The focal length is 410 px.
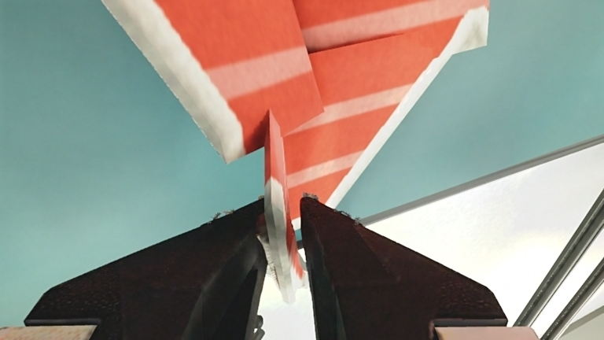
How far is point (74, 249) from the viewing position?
0.699 feet

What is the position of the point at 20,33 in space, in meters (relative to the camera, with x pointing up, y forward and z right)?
(0.049, 0.147, -0.102)

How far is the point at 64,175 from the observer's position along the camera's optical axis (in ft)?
0.612

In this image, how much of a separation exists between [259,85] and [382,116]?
62mm

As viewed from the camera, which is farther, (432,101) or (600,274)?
(600,274)

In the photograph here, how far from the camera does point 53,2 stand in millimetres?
146

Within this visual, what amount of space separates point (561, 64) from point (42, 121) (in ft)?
1.102

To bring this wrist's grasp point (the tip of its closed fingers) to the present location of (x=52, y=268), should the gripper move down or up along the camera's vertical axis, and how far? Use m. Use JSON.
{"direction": "down", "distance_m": 0.039}

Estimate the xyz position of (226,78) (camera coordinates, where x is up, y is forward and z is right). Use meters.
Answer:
(0.020, 0.091, -0.017)

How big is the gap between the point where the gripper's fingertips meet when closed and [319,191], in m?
0.023

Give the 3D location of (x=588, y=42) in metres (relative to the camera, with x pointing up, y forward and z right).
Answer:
(0.095, 0.303, 0.212)

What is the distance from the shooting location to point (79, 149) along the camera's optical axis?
0.183 meters

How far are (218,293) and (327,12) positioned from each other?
0.281ft

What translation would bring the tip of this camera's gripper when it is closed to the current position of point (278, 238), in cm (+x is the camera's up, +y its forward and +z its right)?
(-0.4, -4.5, -0.1)

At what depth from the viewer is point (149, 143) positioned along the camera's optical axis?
7.71 inches

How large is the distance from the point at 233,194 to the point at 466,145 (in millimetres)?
186

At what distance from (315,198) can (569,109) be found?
316 millimetres

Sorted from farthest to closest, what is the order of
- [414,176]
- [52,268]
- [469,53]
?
[414,176], [469,53], [52,268]

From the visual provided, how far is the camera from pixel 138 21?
0.248 ft

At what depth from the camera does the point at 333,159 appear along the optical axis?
15.1 centimetres

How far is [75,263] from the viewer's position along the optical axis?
21.9 cm

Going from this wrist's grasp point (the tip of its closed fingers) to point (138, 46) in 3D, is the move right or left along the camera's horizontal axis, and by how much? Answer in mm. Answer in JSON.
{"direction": "left", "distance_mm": 26}

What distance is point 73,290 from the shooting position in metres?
0.064

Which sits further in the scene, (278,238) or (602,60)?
(602,60)

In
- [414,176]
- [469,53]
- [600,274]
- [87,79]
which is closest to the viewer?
[87,79]

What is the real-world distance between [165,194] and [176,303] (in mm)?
165

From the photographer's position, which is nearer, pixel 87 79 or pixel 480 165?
pixel 87 79
